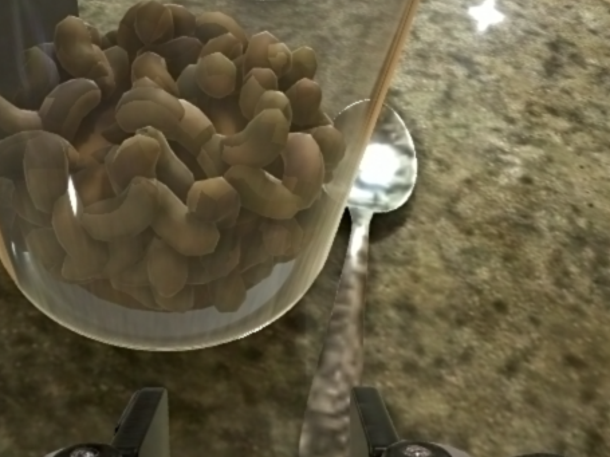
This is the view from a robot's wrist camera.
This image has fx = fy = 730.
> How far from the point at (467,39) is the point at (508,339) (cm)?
19.3 centimeters
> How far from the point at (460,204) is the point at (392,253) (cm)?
4.4 centimeters
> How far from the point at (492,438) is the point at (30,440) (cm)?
13.6 centimeters
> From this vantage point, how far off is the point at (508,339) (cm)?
25.3 centimeters
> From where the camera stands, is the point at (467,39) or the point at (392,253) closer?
the point at (392,253)
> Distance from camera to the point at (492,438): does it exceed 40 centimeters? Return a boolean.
false
